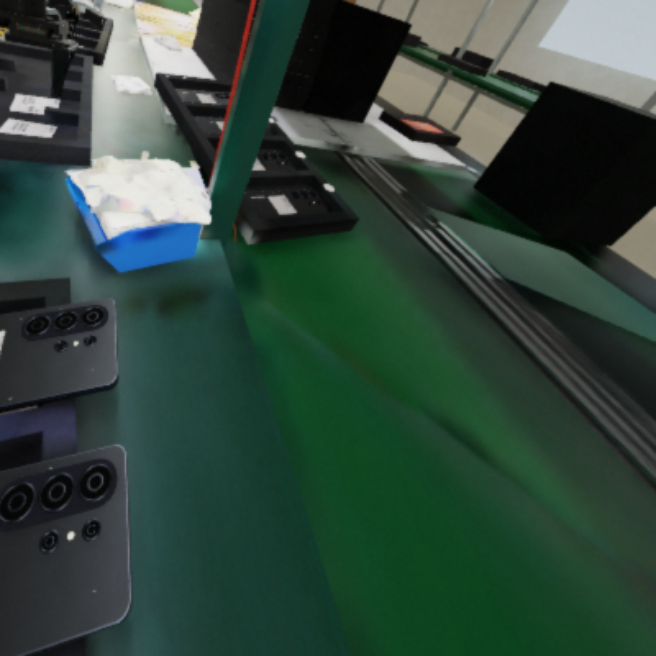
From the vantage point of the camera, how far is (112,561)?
19.8cm

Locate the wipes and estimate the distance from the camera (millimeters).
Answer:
(138,187), 346 millimeters

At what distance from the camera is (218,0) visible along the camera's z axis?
31.04 inches

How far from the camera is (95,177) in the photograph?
0.323 m

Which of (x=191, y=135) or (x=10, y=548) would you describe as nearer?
(x=10, y=548)

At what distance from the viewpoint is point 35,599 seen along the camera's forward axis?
0.180 metres

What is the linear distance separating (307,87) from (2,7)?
744mm

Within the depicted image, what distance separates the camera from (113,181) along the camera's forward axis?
332mm

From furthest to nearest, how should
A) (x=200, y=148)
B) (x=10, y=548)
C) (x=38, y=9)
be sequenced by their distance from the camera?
(x=200, y=148) > (x=38, y=9) > (x=10, y=548)

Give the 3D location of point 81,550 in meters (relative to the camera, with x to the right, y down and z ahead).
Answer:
(-0.135, 0.107, 0.195)

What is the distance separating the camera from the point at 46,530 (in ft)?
0.629

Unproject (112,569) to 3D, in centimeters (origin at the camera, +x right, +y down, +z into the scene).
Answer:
(-11.7, 11.3, 19.7)

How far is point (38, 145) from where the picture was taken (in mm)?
361

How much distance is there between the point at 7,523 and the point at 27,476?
22 millimetres

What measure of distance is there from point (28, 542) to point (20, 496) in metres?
0.023

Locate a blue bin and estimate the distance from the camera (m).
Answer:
[182, 241], 0.375 m

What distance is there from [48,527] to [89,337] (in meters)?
0.116

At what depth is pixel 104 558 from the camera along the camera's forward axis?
19.7 cm

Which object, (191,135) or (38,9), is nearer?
(38,9)
